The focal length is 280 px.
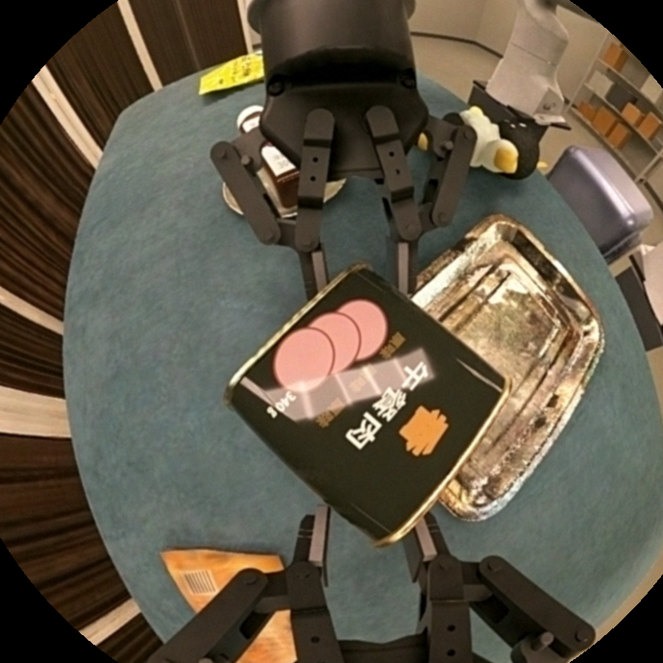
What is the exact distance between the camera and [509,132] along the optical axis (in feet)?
0.688

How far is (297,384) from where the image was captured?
0.104m

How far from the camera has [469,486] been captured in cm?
17.8

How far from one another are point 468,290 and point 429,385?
16.4cm

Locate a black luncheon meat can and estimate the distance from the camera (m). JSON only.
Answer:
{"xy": [370, 406], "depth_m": 0.099}

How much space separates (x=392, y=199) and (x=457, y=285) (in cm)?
14.1

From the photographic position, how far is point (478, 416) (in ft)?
0.311

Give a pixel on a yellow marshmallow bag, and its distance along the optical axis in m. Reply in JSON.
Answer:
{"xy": [230, 76], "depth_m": 0.353}

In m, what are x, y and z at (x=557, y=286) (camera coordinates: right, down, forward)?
(0.238, -0.048, 0.220)

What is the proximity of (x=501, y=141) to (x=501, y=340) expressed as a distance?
210 millimetres

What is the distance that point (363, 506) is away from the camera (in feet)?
0.283

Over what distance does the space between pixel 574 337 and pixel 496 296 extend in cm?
10.7

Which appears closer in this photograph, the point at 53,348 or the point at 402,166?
the point at 402,166

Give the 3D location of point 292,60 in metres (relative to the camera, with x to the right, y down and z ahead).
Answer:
(-0.017, -0.108, 0.071)

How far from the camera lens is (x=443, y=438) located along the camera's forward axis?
93 mm

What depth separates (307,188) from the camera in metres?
0.112

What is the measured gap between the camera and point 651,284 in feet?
0.681

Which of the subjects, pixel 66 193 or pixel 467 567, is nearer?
pixel 467 567
